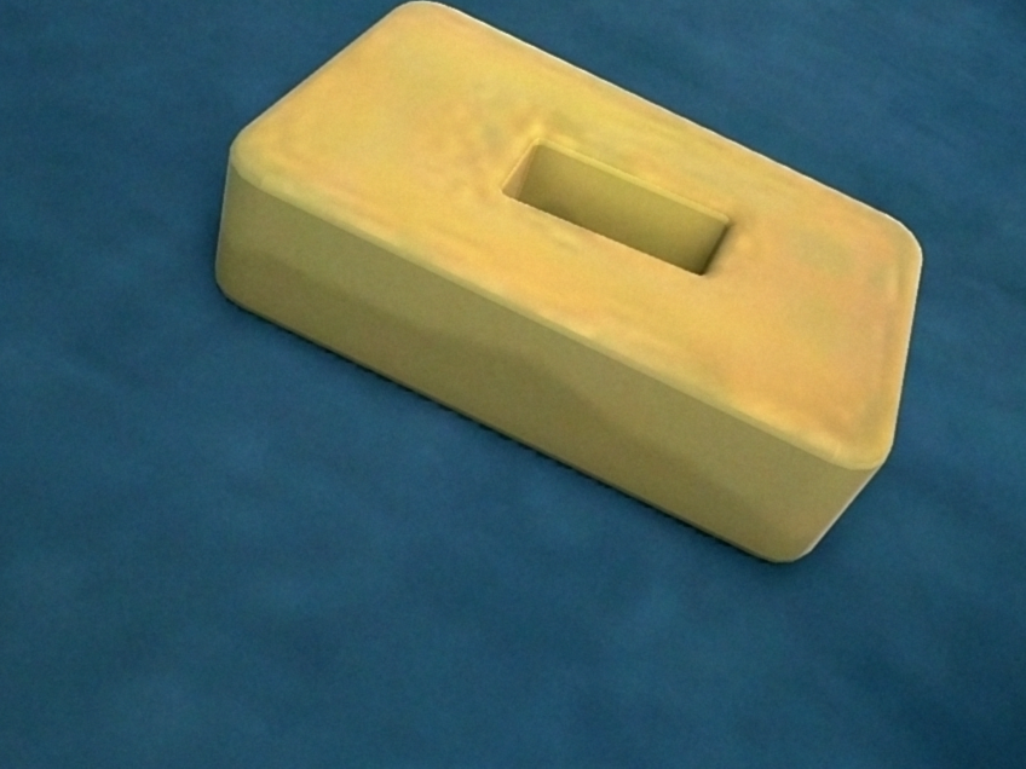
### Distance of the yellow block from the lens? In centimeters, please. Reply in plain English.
The photo places the yellow block at a depth of 16.1 cm.

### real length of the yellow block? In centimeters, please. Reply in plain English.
The estimated length of the yellow block is 11.1 cm.

